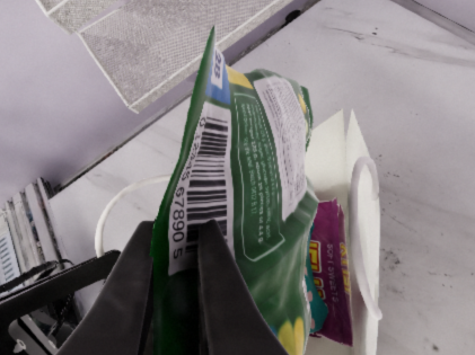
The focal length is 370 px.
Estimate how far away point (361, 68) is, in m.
0.597
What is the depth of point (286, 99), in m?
0.146
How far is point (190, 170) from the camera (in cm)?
8.8
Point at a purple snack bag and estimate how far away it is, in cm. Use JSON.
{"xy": [330, 289], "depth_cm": 34.1}
